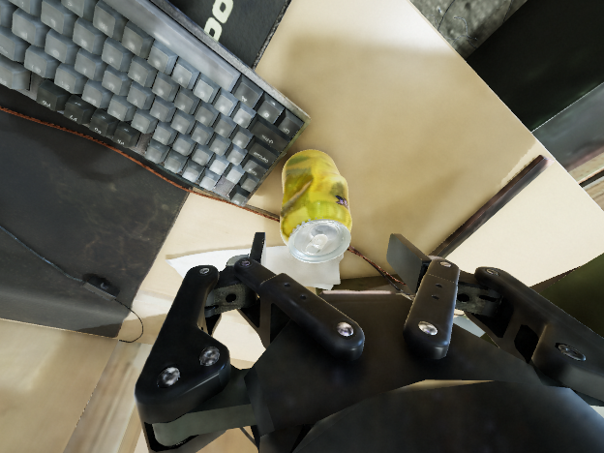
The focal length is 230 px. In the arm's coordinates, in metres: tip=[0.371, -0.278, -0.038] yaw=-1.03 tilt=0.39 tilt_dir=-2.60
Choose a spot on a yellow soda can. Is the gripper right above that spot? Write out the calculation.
Yellow soda can: pixel (320, 224)
Where the gripper would land: (321, 222)
Error right in the image ≈ 0.000 m
Error up in the image ≈ -0.002 m
Image right, in the arm's axes = (cos(yaw), sin(yaw)) = (cos(-1.03), sin(-1.03)) = (0.515, -0.857)
Image up, in the arm's axes = (-sin(yaw), cos(yaw)) = (0.857, 0.515)
Move = error right × image right + error up × image up = 0.000 × (0.515, -0.857) + (-0.002) × (0.857, 0.515) = (-0.002, -0.001) m
Goal = tip + move = (0.371, -0.278) + (-0.002, -0.001) = (0.369, -0.279) m
Length of the move = √((-0.002)² + (-0.001)²) = 0.002 m
Lined up (within 0.02 m)? 0.002 < 0.02, so yes
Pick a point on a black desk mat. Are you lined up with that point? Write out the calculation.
Black desk mat: pixel (67, 224)
Where the gripper would land: (321, 222)
Error right in the image ≈ -0.346 m
Error up in the image ≈ -0.118 m
Image right, in the arm's axes = (cos(yaw), sin(yaw)) = (cos(-1.03), sin(-1.03)) = (0.515, -0.857)
Image up, in the arm's axes = (-sin(yaw), cos(yaw)) = (0.857, 0.515)
Move = error right × image right + error up × image up = -0.346 × (0.515, -0.857) + (-0.118) × (0.857, 0.515) = (-0.279, 0.236) m
Goal = tip + move = (0.371, -0.278) + (-0.279, 0.236) = (0.092, -0.042) m
Length of the move = √((-0.279)² + 0.236²) = 0.365 m
Lined up (within 0.02 m)? 0.365 ≥ 0.02, so no
